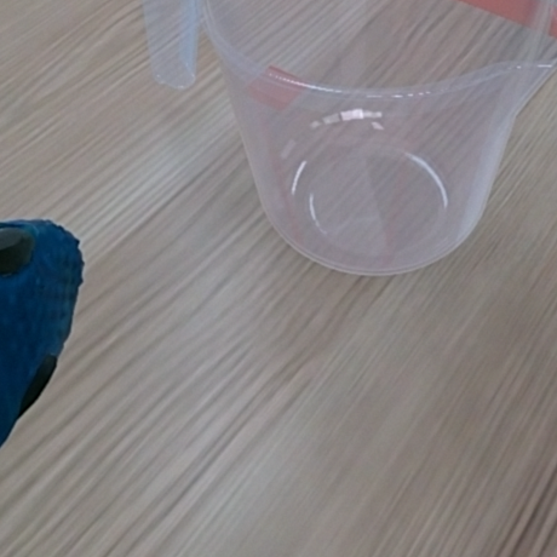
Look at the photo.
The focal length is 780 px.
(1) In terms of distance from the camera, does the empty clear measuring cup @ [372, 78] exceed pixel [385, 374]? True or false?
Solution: true
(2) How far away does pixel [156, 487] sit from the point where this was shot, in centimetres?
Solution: about 21 cm
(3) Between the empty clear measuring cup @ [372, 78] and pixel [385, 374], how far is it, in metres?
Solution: about 0.11 m
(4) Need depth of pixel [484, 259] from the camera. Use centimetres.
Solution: about 25 cm
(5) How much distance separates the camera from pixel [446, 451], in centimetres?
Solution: about 21 cm
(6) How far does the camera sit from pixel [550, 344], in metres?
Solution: about 0.23 m
